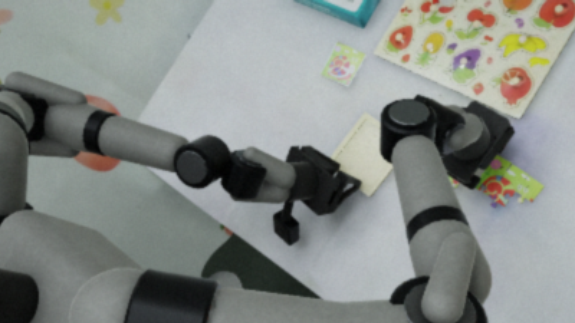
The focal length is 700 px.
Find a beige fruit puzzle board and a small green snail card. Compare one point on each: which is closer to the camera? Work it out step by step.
Beige fruit puzzle board: at (482, 89), depth: about 106.5 cm
Small green snail card: at (341, 68), depth: about 119.2 cm
Depths: 106.5 < 119.2
Closer: beige fruit puzzle board
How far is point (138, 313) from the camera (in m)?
0.54
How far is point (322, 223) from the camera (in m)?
1.14
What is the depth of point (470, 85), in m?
1.07
